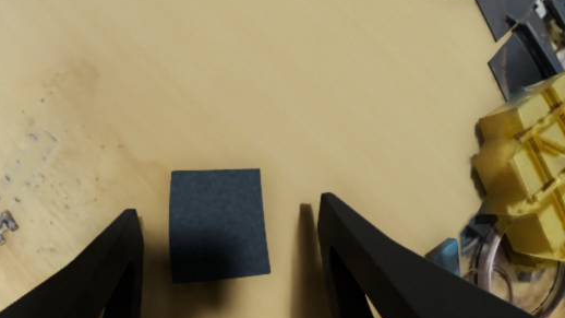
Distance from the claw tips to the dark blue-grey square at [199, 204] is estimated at 0.6 in.
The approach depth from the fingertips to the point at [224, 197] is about 0.5 in.
